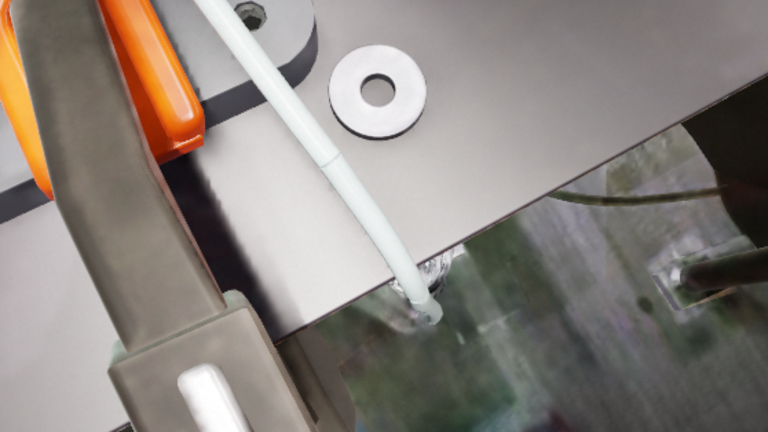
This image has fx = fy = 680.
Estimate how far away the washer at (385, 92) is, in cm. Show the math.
Real span ≈ 2.0 cm
Endpoints: (327, 92), (426, 92)
Span in pixels = 426 - 327 = 99 px
Depth = focal length * real span / span in pixels = 680 * 2.0 / 99 = 13.7 cm
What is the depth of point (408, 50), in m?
0.14
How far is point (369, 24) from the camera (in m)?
0.14
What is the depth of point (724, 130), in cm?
98.1
